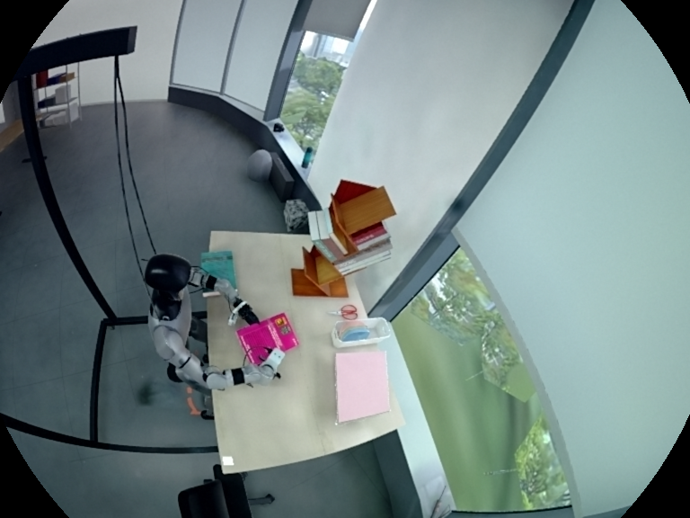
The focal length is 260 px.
is the wooden bookshelf @ column 346, row 202 further away than 1 foot from cam
Return JSON.
Answer: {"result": true}
Depth estimate for the white plastic box @ column 380, row 322, please. [feet] Return JSON.
Answer: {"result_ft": 4.2}
Not the pixel distance, the real one: how far is the white plastic box @ column 380, row 322 from the wooden bookshelf @ column 346, row 202? [feet] Return JSON.
Answer: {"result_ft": 2.0}
camera to the dark ropes @ column 129, row 165 distance pls
[feet] Return JSON.
Answer: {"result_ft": 1.3}
Is the spot at column 135, row 283 further away from the camera than the spot at column 141, row 430? Return JSON.
Answer: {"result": true}
Estimate the camera's range to the spot at column 147, row 334. [feet] Return JSON.
Answer: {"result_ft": 4.8}
How far away does the spot at column 108, row 285 sit from the point where this was shot? [feet] Return JSON.
Answer: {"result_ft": 5.0}
